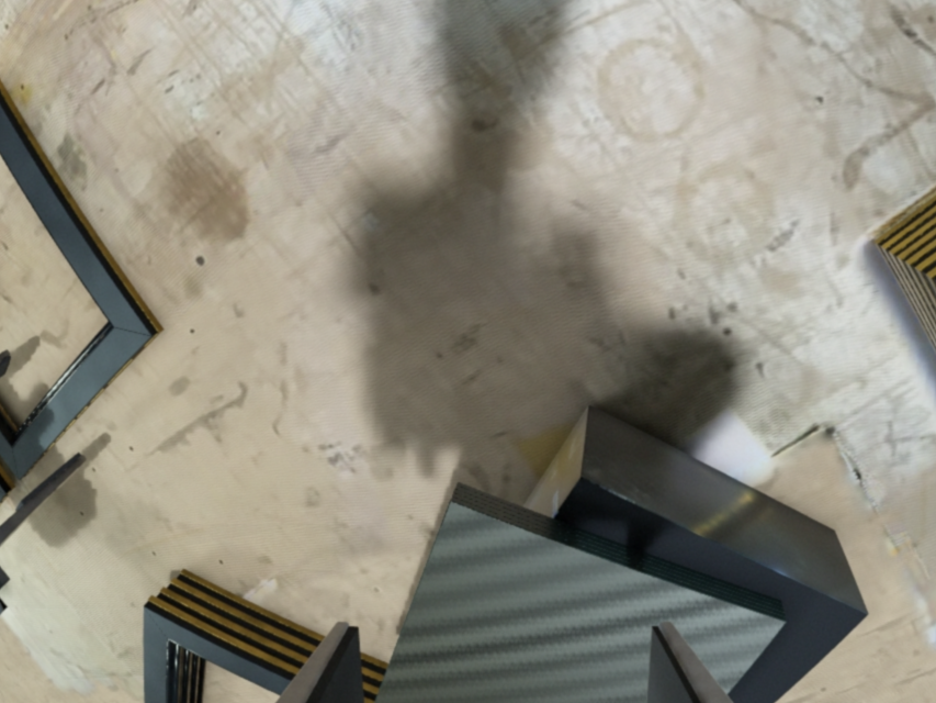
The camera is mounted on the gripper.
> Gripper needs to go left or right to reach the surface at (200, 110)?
Left.
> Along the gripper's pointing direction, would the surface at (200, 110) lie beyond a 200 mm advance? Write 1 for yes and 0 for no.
0
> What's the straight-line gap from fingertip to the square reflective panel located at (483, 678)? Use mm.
134 mm.
